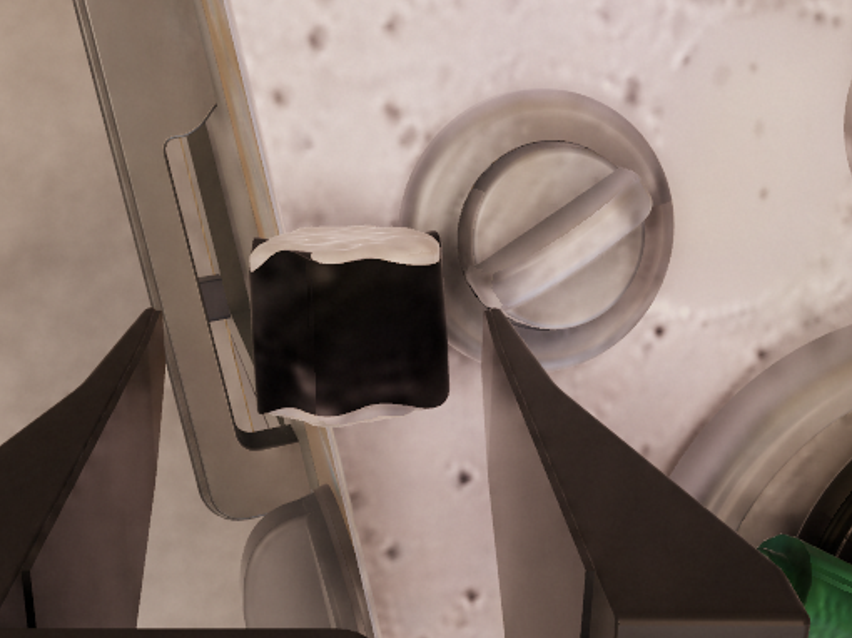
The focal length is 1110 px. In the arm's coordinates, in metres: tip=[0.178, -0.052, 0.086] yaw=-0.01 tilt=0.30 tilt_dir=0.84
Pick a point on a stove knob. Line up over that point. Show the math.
Stove knob: pixel (525, 209)
Spot straight below the gripper: (308, 320)
Offset right in the image ≈ 0.038 m
Offset up in the image ≈ 0.021 m
Image right, in the arm's axes = (cos(yaw), sin(yaw)) = (cos(-0.01), sin(-0.01)) = (1.000, -0.010)
Image up, in the arm's axes = (-sin(yaw), cos(yaw)) = (0.010, 1.000)
Move = offset right × image right + offset up × image up = 0.038 × (1.000, -0.010) + 0.021 × (0.010, 1.000) = (0.038, 0.021) m
New position = tip + move = (0.178, -0.052) + (0.038, 0.021) = (0.216, -0.031) m
Distance to move = √(0.038² + 0.021²) = 0.043 m
Lined up before moving (within 0.02 m)? 0.043 ≥ 0.02, so no
